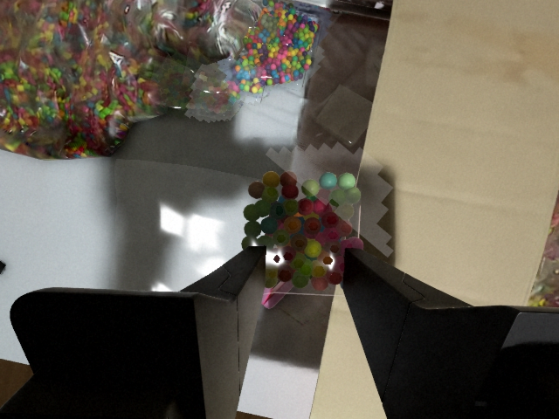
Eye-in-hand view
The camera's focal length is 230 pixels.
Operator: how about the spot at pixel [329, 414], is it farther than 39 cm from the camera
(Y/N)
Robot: N.
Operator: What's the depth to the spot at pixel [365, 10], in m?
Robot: 0.279 m.
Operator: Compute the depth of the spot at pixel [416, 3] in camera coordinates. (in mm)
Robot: 155 mm.
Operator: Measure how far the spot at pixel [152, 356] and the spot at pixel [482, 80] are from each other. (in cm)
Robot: 22.2 cm.
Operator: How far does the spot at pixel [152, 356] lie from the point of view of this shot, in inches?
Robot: 1.5 in.
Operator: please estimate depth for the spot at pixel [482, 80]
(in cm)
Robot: 15.5 cm.
